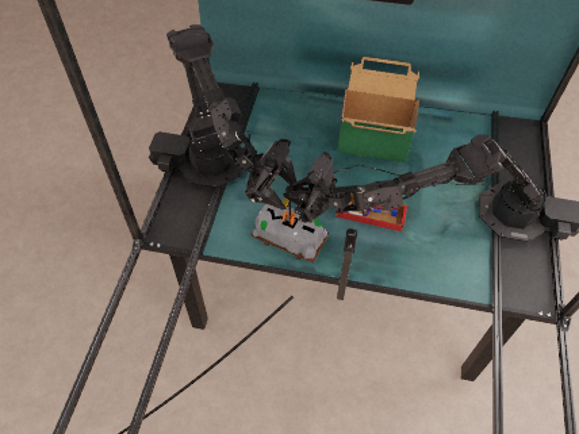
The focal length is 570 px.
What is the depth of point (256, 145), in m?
1.864
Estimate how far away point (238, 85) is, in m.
2.026
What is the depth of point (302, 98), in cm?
200.2
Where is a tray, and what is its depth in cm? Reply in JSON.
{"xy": [386, 223], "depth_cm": 167.3}
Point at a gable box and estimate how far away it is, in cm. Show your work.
Location: (388, 98)
Edges: (373, 158), (387, 59)
Apparent size = √((387 − 373)² + (158 − 59)²) = 100 px
Physical size ≈ 31.2 cm
Depth = focal length × physical size ÷ apparent size = 570 × 31.2 ÷ 100 = 177.8 cm
